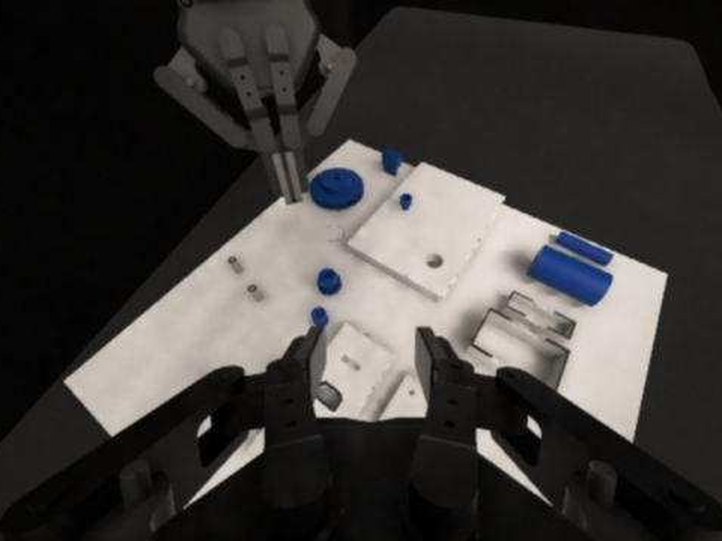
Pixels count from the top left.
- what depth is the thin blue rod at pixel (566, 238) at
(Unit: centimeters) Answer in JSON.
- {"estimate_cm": 29.4}
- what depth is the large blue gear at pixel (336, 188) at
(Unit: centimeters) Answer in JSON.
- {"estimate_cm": 33.7}
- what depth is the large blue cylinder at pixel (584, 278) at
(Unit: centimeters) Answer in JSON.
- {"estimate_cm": 25.0}
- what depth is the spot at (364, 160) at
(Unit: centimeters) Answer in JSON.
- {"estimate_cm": 39.2}
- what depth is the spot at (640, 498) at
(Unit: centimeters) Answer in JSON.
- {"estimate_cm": 5.9}
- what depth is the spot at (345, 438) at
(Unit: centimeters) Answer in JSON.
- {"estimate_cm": 7.7}
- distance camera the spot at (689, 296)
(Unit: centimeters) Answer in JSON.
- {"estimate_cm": 27.5}
